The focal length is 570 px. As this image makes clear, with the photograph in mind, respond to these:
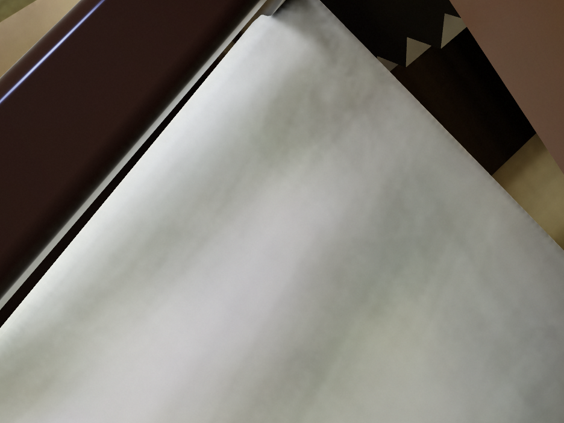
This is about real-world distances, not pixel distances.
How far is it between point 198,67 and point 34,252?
72mm

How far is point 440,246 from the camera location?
48.9 cm

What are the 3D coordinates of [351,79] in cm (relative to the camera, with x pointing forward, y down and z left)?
(47.3, -11.1, -5.8)

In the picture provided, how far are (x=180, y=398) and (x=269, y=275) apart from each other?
0.12 meters

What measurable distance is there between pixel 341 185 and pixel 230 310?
0.14 meters

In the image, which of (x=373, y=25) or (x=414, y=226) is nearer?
(x=414, y=226)

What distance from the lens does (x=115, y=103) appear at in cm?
15.9

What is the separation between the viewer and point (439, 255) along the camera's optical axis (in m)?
0.49

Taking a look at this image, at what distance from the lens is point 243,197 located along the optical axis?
0.45 metres

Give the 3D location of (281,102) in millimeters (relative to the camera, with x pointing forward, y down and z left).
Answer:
(457, -88, 0)

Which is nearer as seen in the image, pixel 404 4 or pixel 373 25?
pixel 404 4

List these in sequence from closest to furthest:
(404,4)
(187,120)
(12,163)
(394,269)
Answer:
(12,163)
(187,120)
(394,269)
(404,4)

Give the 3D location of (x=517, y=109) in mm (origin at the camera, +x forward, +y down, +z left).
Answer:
(989, -178, -412)

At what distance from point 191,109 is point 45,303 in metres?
0.18

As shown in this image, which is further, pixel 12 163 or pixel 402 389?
pixel 402 389

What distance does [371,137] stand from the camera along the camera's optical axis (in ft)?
1.56

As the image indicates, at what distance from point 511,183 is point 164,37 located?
94.9cm

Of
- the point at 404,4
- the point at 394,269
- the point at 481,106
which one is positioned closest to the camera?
the point at 394,269

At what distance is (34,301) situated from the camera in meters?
0.42

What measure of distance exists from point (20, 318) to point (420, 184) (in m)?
0.33

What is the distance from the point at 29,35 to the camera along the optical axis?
0.79 m

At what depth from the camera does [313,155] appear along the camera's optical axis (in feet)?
1.51

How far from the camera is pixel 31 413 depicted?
0.41 m
